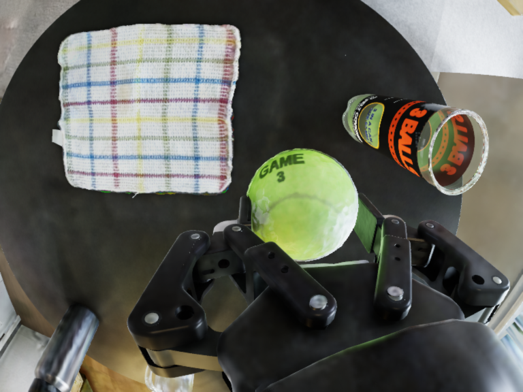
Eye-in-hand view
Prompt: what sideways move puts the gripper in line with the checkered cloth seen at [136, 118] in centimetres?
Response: 19.7 cm left

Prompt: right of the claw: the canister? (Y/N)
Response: Y

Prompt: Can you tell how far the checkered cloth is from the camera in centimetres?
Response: Approx. 35.5 cm

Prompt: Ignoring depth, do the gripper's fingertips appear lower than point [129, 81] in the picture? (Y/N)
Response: Y

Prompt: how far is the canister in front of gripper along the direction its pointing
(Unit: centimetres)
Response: Approx. 5.9 cm

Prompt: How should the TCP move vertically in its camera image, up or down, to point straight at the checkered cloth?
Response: Up

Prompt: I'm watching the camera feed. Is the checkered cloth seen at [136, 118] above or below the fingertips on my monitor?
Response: Above

